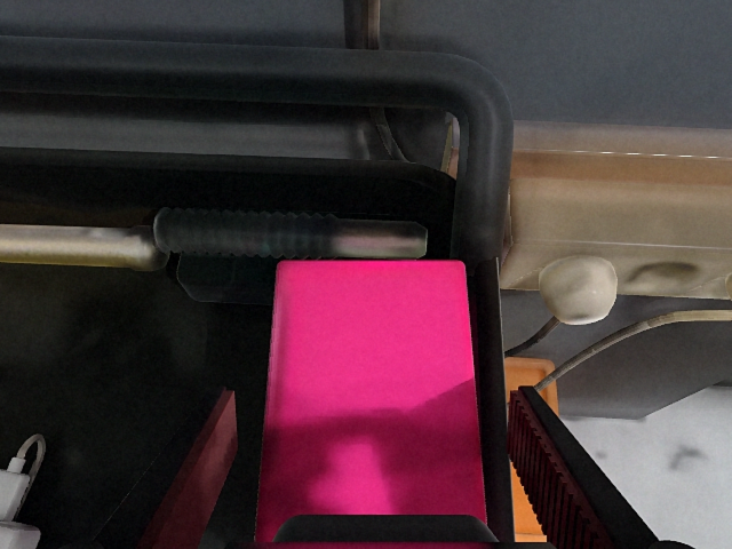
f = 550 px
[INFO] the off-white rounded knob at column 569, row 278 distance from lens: 27.3cm
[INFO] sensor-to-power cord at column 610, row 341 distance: 34.4cm
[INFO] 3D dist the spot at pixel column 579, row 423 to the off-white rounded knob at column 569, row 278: 66.6cm
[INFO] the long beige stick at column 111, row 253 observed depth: 25.8cm
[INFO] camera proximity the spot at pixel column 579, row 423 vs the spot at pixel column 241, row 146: The spot at pixel column 241, row 146
